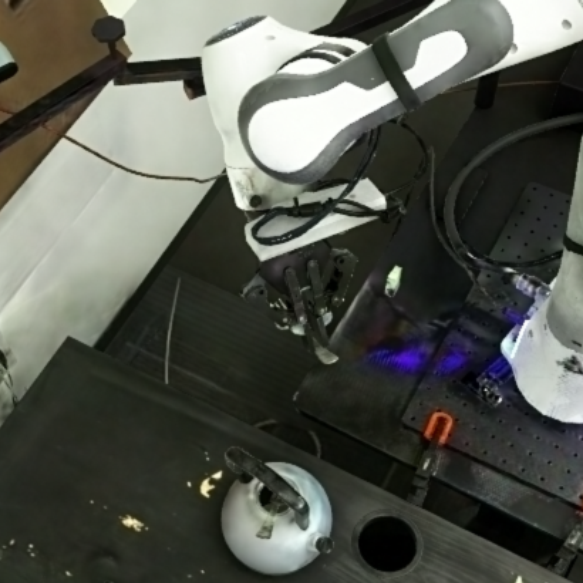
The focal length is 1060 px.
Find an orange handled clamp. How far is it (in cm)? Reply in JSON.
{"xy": [440, 420], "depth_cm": 136.1}
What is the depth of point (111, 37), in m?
1.209
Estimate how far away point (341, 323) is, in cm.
147.5
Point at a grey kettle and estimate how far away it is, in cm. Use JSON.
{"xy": [258, 478], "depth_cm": 122.0}
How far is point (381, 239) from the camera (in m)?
2.486
